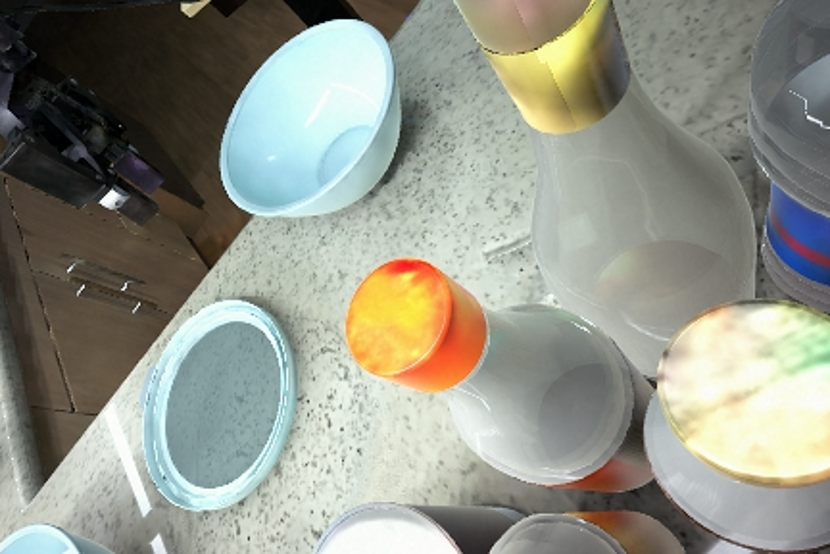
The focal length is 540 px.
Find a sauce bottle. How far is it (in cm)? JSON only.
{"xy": [575, 418], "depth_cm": 17.6}
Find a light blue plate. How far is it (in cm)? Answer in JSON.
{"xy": [198, 412], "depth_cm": 51.1}
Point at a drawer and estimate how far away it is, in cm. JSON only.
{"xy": [171, 235], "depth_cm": 185.1}
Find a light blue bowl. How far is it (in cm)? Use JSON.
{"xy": [335, 122], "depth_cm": 52.9}
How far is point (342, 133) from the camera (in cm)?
52.8
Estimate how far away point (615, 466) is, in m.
0.207
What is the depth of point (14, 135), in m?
0.350
